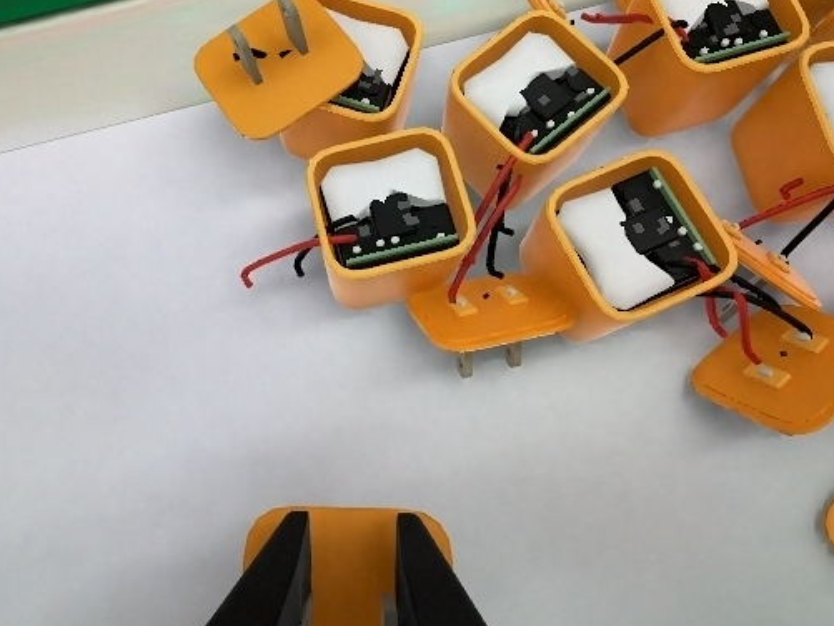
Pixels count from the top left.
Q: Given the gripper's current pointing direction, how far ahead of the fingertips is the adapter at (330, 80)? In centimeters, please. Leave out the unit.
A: 7.6
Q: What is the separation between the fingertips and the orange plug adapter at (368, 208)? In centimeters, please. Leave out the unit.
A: 7.2
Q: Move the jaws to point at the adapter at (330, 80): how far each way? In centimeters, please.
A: 0.7 to the left and 5.9 up
